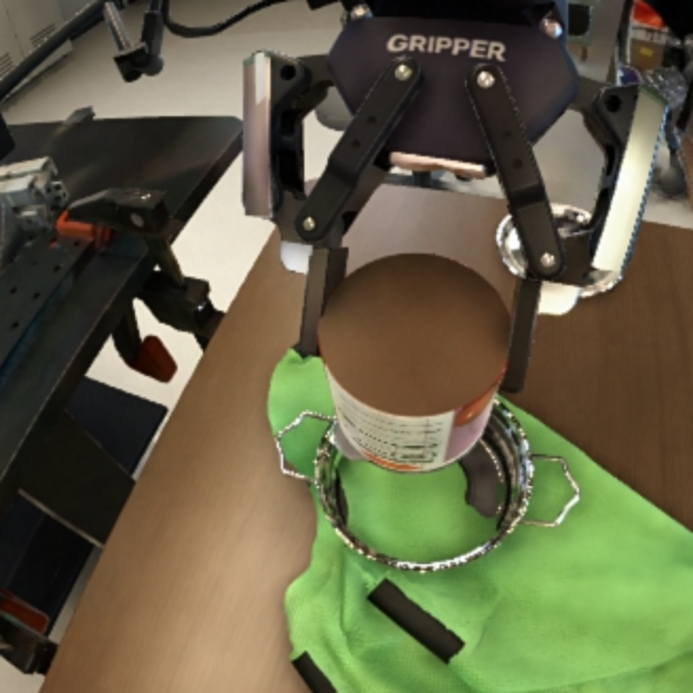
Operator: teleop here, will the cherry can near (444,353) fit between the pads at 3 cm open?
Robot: No
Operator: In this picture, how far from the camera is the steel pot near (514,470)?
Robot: 23.6 cm
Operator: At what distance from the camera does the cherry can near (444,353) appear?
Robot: 16.3 cm
